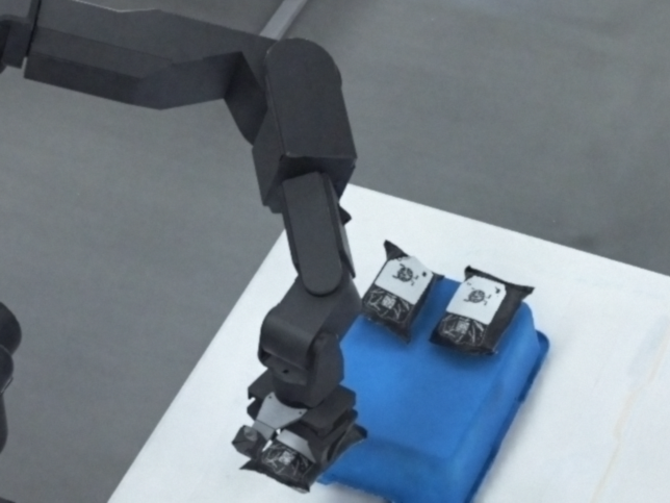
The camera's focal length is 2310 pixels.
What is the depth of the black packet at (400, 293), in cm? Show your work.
Actual size ≈ 6.7 cm
Opposite edges: (373, 279), (424, 306)
Apparent size = √((424 - 373)² + (306 - 279)²) = 58 px
Distance from the camera = focal length × actual size / apparent size = 2310 × 6.7 / 58 = 266.8 cm
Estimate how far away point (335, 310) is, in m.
2.386
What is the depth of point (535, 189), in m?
4.121
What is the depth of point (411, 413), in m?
2.612
